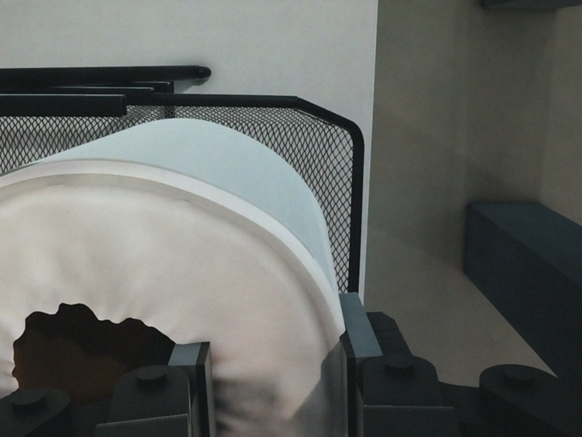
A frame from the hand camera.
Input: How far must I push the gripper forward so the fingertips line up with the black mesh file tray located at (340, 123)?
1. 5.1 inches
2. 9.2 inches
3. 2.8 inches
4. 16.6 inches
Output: 2
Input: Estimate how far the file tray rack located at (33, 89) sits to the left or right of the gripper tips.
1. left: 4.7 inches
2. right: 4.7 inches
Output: 1
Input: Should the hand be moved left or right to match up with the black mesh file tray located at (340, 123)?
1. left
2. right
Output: 2
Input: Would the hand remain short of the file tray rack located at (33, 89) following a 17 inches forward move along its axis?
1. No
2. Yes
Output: 1
